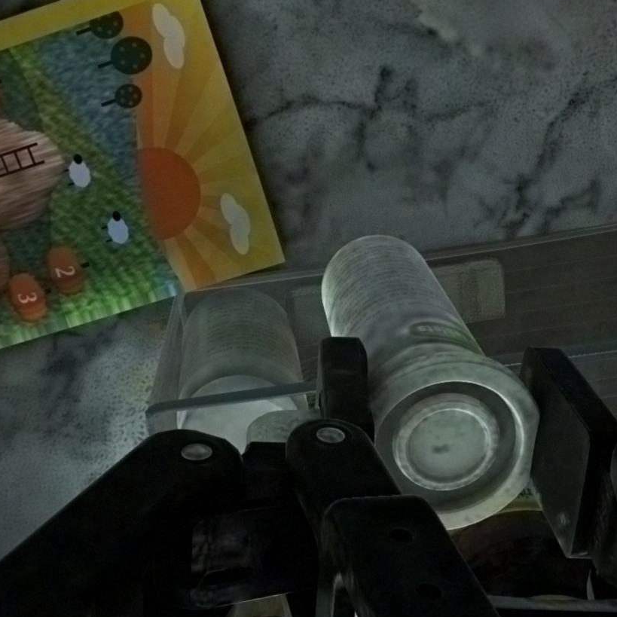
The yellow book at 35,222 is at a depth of 38 centimetres.
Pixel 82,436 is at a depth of 44 centimetres.
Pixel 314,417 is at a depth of 14 centimetres.
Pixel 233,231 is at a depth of 38 centimetres.
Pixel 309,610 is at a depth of 12 centimetres.
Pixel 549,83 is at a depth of 39 centimetres.
